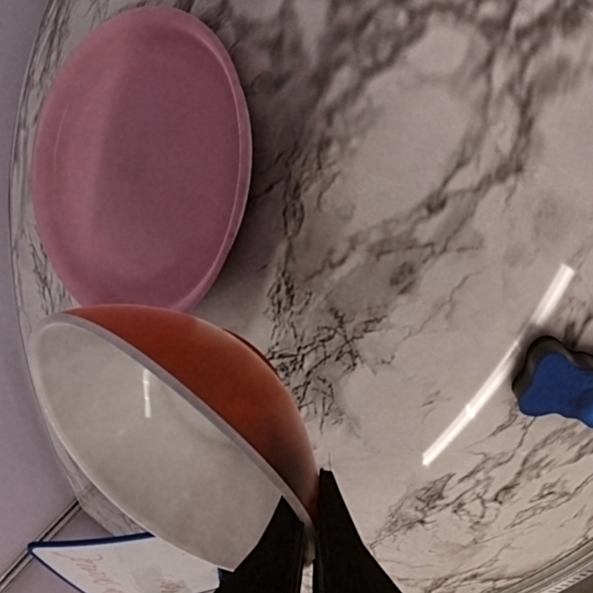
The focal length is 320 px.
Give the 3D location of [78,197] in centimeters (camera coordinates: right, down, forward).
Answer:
(-16.6, -7.6, 19.6)

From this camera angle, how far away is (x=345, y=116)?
0.13 metres

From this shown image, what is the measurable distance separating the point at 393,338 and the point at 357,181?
0.08 m

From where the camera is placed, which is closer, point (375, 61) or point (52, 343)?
point (52, 343)

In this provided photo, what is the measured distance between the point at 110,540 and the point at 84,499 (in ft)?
1.76

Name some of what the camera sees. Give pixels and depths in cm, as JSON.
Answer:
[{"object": "whiteboard eraser", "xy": [538, 386], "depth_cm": 11.9}, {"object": "bowl", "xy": [130, 380], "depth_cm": 12.7}, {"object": "pink plate", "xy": [175, 137], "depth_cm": 15.5}]

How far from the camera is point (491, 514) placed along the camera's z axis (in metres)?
0.17

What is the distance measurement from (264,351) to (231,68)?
0.494 ft

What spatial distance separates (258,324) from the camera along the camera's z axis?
0.18m

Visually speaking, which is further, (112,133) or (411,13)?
(112,133)

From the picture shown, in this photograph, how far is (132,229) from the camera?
18.6 cm

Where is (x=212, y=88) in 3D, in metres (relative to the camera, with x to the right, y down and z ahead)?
(-0.044, -0.108, 0.138)

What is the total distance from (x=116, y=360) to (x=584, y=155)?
0.748 ft

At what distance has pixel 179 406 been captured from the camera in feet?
0.45

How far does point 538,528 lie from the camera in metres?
0.16

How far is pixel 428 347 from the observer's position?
0.500 ft

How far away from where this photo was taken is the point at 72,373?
4.13 inches

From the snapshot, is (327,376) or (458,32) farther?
(327,376)
